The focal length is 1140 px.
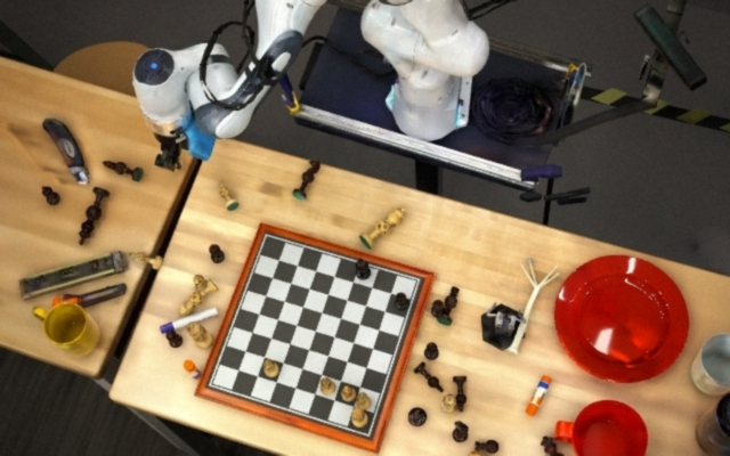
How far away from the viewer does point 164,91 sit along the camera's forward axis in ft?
6.408

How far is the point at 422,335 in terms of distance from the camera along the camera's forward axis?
7.342 ft

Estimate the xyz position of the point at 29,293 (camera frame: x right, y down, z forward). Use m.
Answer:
(-0.680, 0.133, 2.299)

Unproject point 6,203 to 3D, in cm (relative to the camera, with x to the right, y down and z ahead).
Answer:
(-75.5, -5.2, 239.1)

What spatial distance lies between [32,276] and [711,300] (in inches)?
53.45

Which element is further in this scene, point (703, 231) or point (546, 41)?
point (546, 41)

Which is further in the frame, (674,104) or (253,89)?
(674,104)

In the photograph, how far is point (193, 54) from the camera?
6.495ft

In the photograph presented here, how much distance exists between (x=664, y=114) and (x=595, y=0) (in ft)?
1.426

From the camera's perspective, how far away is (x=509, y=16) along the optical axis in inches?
140.47

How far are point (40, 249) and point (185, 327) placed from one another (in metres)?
0.357

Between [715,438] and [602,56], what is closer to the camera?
[715,438]

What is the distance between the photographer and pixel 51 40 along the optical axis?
365.9 centimetres

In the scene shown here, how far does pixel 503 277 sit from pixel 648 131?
1.337 m

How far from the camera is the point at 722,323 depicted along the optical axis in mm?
2211

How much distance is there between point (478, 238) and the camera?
7.555 ft

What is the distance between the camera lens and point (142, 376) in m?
2.242
